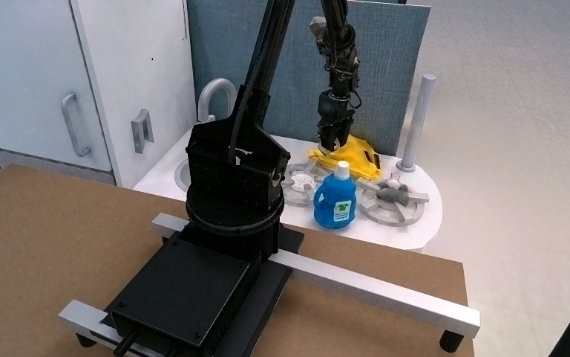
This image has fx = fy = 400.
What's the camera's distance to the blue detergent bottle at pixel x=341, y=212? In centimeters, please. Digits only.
66.2
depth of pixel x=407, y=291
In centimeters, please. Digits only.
40.3
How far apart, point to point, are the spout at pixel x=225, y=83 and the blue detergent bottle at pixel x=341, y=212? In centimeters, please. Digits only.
34.6
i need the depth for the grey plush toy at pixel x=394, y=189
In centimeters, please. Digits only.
72.2
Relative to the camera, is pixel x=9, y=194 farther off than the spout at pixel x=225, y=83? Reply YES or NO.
NO
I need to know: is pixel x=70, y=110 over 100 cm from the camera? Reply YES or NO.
NO
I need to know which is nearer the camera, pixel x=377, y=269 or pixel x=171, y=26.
pixel x=377, y=269
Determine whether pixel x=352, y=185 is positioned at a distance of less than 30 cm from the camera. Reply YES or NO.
NO
